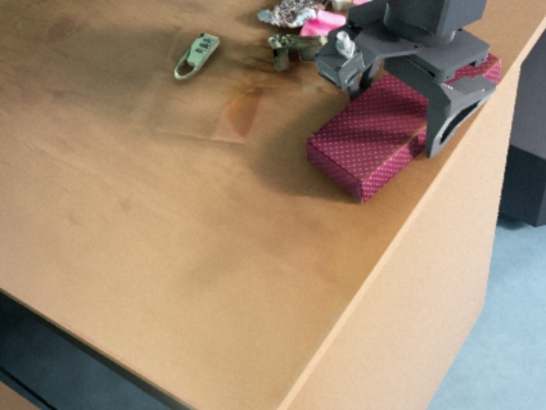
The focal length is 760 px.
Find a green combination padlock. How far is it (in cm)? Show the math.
Position in the image: (198, 45)
Endpoints: (177, 79), (211, 36)
Size in pixels = √((211 - 177)² + (79 - 36)²) = 55 px
Actual size ≈ 5.5 cm
Depth = focal length · actual size / size in pixels = 760 · 5.5 / 55 = 76.0 cm
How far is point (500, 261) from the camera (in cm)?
140.8
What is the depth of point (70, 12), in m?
0.789
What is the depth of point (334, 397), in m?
0.733
